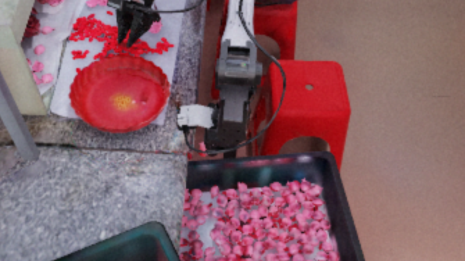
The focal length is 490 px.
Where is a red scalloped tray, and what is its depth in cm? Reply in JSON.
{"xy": [110, 97], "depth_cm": 128.2}
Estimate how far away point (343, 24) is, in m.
2.58
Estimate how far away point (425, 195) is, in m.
2.02
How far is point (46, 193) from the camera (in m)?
1.12
